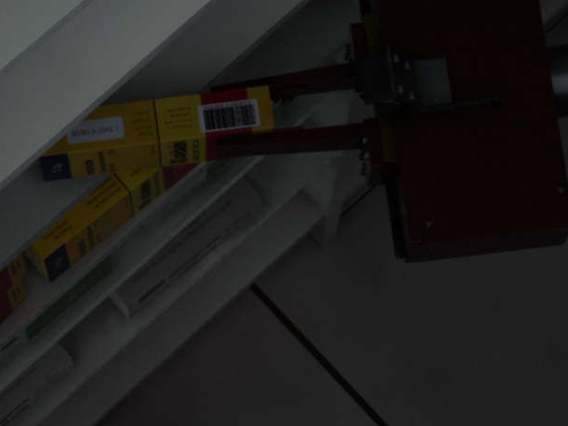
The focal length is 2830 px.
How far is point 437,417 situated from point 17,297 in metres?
0.694

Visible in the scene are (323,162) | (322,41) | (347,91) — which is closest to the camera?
(322,41)

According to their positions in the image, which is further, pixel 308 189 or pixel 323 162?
pixel 308 189

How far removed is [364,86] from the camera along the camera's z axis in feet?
4.593

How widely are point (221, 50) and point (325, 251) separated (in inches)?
30.22

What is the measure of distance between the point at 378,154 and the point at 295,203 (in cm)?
72.1

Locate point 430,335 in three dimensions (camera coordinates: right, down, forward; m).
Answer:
(0.116, 0.097, 2.237)

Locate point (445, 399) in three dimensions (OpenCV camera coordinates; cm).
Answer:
(12.7, 14.6, 222.5)

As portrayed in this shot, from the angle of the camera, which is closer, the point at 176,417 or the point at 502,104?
the point at 502,104

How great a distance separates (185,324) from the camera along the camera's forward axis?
2117 mm

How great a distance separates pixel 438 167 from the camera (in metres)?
1.418

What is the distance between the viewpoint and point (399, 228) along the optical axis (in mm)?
1439

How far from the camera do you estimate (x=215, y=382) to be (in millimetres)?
2223

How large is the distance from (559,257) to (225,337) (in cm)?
27.3

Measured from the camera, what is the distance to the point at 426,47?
143.2cm

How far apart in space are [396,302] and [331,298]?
52 mm

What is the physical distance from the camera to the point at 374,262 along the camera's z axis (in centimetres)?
225.0

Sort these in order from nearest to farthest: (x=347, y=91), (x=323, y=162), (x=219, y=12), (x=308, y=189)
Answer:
(x=219, y=12), (x=347, y=91), (x=323, y=162), (x=308, y=189)

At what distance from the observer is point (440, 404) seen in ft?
7.296

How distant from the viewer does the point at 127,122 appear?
56.03 inches

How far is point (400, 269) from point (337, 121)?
36.9 centimetres

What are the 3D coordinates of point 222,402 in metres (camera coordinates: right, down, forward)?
(-0.048, 0.148, 2.219)
